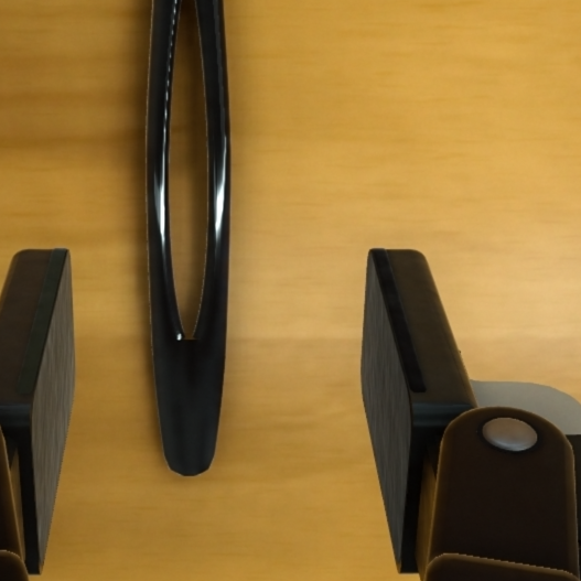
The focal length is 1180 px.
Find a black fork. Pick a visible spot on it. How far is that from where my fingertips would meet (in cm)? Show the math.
Where the fingertips would meet: pixel (219, 313), depth ≈ 15.5 cm
Black fork: pixel (189, 355), depth ≈ 20.4 cm
Ahead = object depth - fingertip depth = 20.4 - 15.5 = 4.9 cm
Right of the fingertips ≈ -0.5 cm
Down from the fingertips ≈ 0.9 cm
Total distance = √(ahead² + right² + down²) = √(4.9² + (-0.5)² + 0.9²) = 5.0 cm
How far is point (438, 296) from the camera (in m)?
0.137
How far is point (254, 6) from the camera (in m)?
0.192
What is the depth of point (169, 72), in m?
0.188
